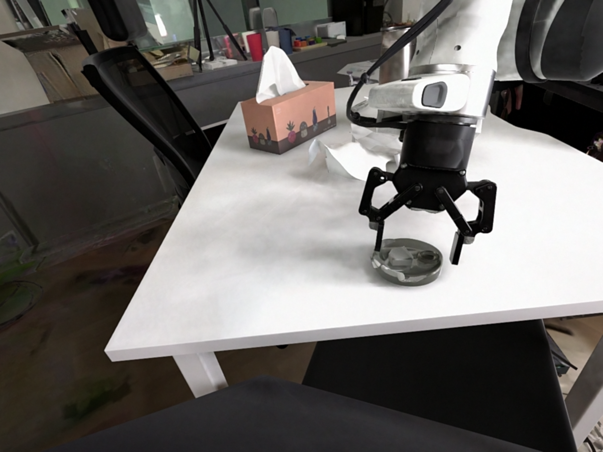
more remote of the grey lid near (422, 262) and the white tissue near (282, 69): The white tissue.
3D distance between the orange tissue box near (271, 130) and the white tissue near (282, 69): 16.6 centimeters.
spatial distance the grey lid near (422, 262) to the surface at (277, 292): 19.1 centimeters.
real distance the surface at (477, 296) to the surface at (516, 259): 9.3 centimeters.
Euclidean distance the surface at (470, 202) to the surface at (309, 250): 28.4 centimeters.
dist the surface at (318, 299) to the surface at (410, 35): 30.0 centimeters.
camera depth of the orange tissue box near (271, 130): 80.6 centimeters.
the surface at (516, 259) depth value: 43.1 centimeters.
